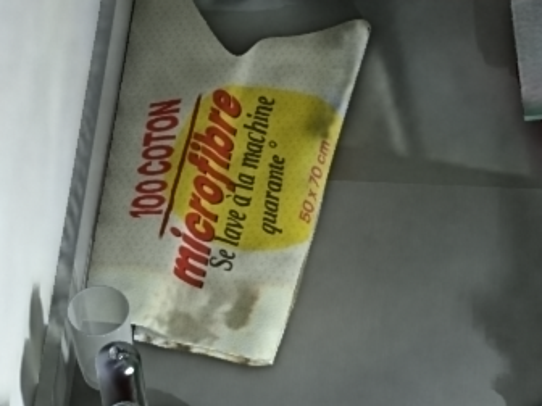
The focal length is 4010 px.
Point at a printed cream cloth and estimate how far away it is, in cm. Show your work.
Location: (170, 189)
Edge pixels: (108, 158), (322, 195)
Size in pixels = √((322 - 108)² + (195 - 158)²) = 217 px
True size ≈ 26.0 cm
Depth = focal length × true size / size in pixels = 4010 × 26.0 / 217 = 480.5 cm
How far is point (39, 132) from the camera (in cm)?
440.7
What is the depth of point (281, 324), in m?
4.625
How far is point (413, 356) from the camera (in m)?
4.608
